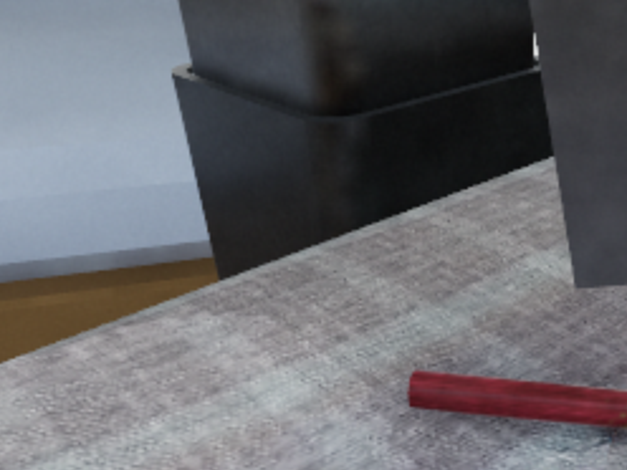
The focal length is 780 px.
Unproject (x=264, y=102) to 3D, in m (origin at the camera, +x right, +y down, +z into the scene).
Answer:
(-0.019, -0.062, 0.396)

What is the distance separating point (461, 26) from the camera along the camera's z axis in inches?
15.20

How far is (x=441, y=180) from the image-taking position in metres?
0.40

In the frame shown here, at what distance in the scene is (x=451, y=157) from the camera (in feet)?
1.29

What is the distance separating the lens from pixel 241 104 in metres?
0.41

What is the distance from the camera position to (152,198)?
3.840 ft

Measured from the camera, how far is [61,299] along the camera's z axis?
1.21 metres

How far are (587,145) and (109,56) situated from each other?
1.68 metres

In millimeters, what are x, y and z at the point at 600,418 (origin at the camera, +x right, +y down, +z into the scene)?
(51, 33, 131)

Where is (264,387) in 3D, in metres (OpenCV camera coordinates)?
(-0.008, 0.030, 0.157)

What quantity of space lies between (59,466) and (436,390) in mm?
64

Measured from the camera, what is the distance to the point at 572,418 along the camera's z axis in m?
0.13

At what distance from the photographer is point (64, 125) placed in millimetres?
1281

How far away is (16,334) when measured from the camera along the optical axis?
122.5cm
